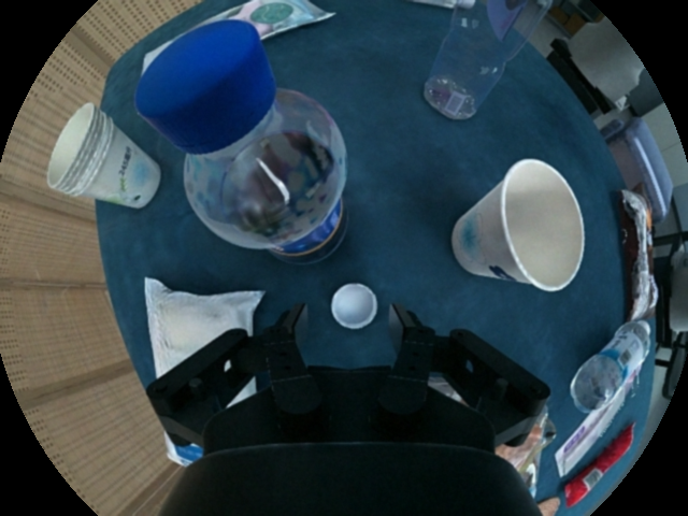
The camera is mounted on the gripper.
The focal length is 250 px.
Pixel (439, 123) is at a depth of 19 cm.
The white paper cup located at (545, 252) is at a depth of 13 cm.
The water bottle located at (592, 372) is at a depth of 14 cm.
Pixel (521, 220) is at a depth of 15 cm.
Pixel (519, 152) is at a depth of 19 cm.
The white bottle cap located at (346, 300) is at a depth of 18 cm.
